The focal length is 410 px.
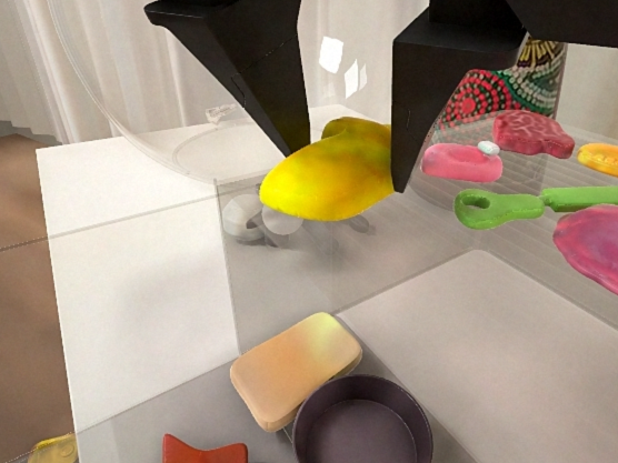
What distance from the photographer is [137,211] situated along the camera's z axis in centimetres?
43.1

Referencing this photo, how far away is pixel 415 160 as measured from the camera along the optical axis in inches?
5.36

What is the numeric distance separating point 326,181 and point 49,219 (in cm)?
37.5

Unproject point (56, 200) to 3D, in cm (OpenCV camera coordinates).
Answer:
(-25.9, -3.3, 45.2)

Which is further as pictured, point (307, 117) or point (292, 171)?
point (307, 117)

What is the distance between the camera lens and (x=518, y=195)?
6.82 inches

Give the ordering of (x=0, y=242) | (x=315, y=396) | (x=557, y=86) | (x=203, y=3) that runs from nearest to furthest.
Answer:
(x=203, y=3) → (x=315, y=396) → (x=557, y=86) → (x=0, y=242)

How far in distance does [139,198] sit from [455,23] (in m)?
0.41

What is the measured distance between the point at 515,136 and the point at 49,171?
510mm

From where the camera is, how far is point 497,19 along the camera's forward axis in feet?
0.31

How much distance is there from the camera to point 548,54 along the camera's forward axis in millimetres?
339

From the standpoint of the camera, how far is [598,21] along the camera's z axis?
0.237ft

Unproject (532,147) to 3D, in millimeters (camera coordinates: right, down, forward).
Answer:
(130, -49, 225)

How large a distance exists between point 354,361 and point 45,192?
398mm

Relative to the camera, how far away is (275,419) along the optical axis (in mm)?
213

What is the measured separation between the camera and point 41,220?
5.546ft

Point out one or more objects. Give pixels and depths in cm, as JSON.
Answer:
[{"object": "pink wavy-edged disc", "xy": [598, 233], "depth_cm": 13.7}, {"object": "tan toy toast", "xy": [337, 352], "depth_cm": 24.6}, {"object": "dark toy pot", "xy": [369, 455], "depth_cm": 20.4}, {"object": "pink rounded toy", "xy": [474, 168], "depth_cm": 19.6}, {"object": "yellow mold", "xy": [351, 149], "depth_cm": 15.7}]

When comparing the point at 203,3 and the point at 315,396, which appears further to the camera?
the point at 315,396
